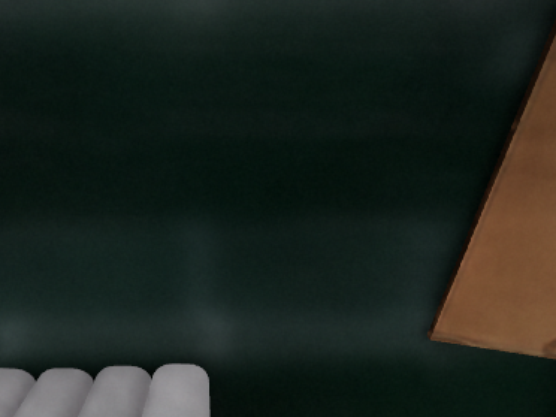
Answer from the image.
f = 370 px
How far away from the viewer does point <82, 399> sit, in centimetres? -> ~15.1 centimetres
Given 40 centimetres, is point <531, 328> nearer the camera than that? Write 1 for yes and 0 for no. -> 1
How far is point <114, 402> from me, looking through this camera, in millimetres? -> ~142 millimetres
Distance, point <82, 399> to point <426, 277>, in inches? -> ~6.3 inches
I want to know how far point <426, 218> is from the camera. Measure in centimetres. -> ~16.1 centimetres
